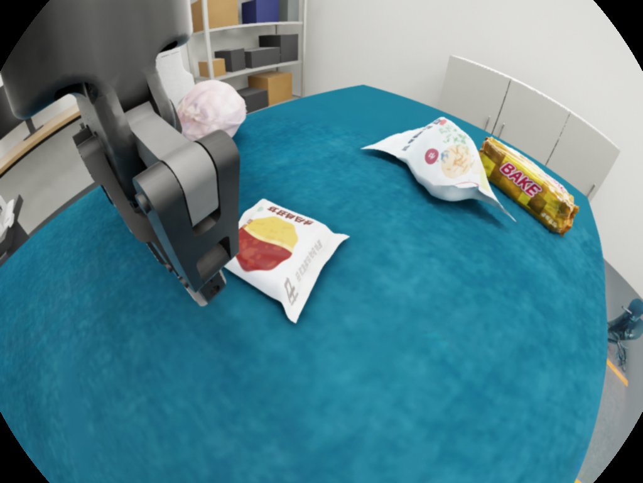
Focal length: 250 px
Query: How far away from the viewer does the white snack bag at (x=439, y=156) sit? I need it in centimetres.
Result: 26.3 centimeters or so.
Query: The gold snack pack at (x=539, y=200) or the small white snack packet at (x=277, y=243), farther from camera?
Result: The gold snack pack is the more distant one.
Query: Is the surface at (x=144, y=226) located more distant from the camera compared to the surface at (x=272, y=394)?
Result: nope
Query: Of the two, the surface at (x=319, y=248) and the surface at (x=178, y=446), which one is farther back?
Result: The surface at (x=319, y=248) lies farther out.
